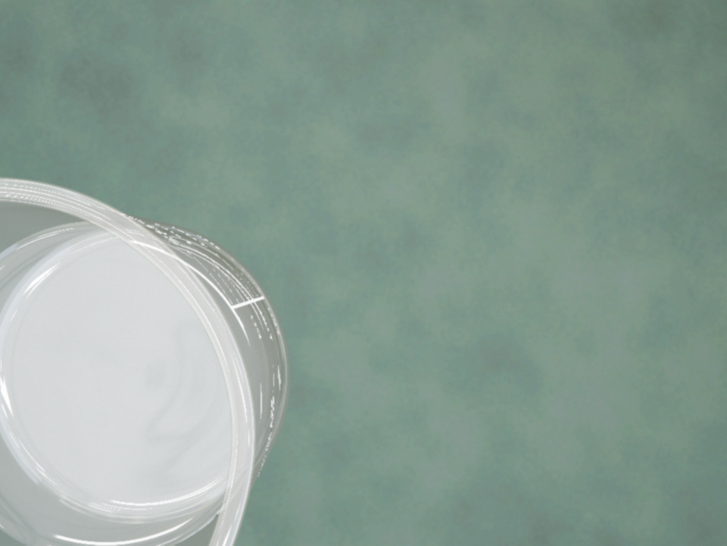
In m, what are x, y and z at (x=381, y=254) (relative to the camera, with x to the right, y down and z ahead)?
(0.004, -0.004, 0.245)

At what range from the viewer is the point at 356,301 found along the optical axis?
24.5cm

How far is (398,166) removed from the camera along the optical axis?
0.24 metres

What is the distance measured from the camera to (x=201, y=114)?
0.24 meters

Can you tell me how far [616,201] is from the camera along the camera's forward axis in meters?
0.24

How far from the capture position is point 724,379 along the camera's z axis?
24.5cm

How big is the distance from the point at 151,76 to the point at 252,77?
22 mm

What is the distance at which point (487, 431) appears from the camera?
0.24 m

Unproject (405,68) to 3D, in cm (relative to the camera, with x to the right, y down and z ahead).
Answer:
(0.9, -4.4, 24.5)

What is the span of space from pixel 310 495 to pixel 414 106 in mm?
86

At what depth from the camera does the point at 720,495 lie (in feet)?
0.80

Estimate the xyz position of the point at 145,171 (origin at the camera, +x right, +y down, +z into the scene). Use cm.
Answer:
(-4.7, -2.2, 24.5)

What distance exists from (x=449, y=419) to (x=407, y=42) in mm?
81

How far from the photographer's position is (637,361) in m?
0.24

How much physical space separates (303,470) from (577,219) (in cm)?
7.9

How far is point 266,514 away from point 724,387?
0.333ft

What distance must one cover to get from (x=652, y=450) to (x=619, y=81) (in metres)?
0.08

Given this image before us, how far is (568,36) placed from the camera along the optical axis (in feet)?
0.80
